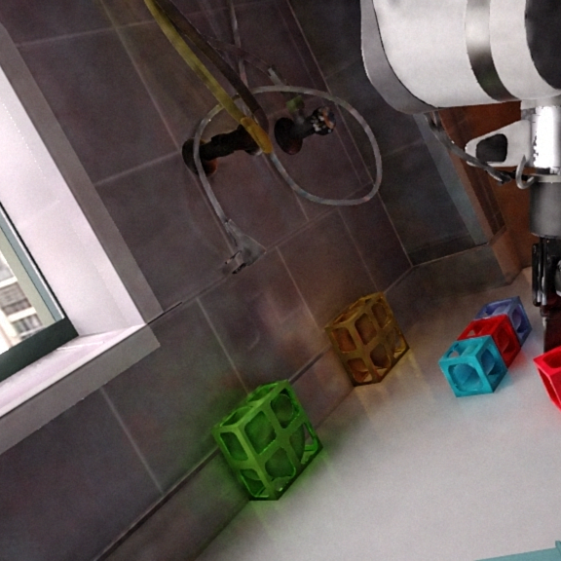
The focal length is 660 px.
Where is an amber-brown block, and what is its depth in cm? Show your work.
Location: (360, 333)
Edge pixels: (350, 304), (386, 375)
Apparent size = sqrt((386 - 350)^2 + (375 - 304)^2) = 80 px
True size: about 11.0 cm
Distance from the camera = focal length * true size / apparent size = 660 * 11.0 / 80 = 90.8 cm
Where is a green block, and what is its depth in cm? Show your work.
Location: (252, 439)
Edge pixels: (245, 398), (292, 482)
Apparent size = sqrt((292 - 245)^2 + (482 - 398)^2) = 96 px
True size: about 10.3 cm
Distance from the camera = focal length * true size / apparent size = 660 * 10.3 / 96 = 70.8 cm
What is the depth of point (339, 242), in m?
0.945
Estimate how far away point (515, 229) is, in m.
0.988
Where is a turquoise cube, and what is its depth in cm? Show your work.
Location: (460, 370)
Edge pixels: (447, 380), (499, 354)
Apparent size = sqrt((499 - 447)^2 + (380 - 354)^2) = 58 px
True size: about 6.2 cm
Distance from the camera = focal length * true size / apparent size = 660 * 6.2 / 58 = 70.6 cm
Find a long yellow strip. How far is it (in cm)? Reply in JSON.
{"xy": [154, 11], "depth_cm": 74.0}
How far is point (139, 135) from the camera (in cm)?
73.2
